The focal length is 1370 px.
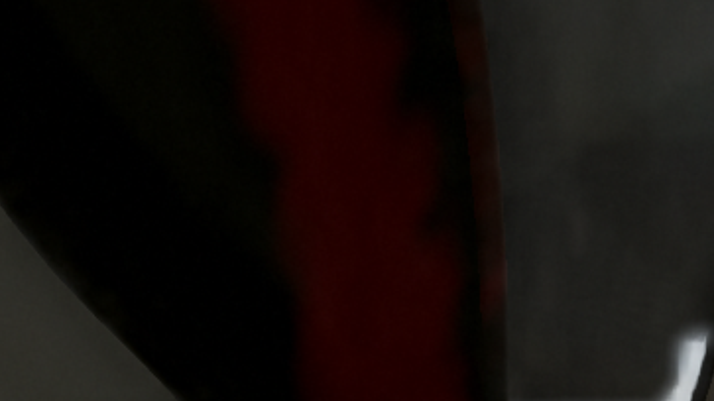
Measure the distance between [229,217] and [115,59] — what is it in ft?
0.040

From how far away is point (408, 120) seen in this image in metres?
0.082

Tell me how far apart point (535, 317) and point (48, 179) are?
56mm

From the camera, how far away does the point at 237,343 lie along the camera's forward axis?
3.50 inches

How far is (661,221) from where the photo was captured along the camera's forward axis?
12.0cm

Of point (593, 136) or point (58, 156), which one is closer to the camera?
point (58, 156)

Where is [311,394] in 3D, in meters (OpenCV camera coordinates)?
(-0.003, 0.013, 0.091)

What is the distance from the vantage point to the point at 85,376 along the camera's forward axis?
130 mm

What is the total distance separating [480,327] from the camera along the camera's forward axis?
0.295 ft

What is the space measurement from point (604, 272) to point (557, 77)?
0.020 meters

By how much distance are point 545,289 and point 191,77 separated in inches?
2.15

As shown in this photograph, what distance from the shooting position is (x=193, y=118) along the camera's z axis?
0.264 feet

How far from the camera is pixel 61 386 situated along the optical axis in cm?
13.1

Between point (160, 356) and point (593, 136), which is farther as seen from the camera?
point (593, 136)

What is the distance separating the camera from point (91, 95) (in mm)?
80

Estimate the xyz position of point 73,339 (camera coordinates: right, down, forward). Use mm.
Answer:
(-26, 13, 128)

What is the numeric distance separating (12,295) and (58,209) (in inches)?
1.69

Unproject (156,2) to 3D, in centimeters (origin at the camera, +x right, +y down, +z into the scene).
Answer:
(-1.1, -1.1, 7.7)

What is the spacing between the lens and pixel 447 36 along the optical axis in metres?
0.081

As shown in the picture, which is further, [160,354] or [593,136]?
[593,136]
